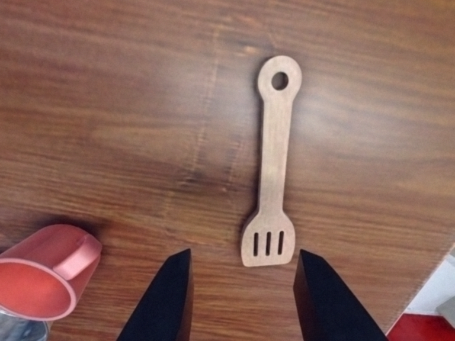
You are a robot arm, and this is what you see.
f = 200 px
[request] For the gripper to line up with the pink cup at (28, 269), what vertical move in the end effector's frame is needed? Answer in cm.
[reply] 5.4 centimeters down
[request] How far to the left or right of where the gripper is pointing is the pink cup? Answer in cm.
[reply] 15.9 centimeters left
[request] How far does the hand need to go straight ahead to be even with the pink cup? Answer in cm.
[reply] 4.4 centimeters
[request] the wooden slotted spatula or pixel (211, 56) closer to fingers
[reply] The wooden slotted spatula
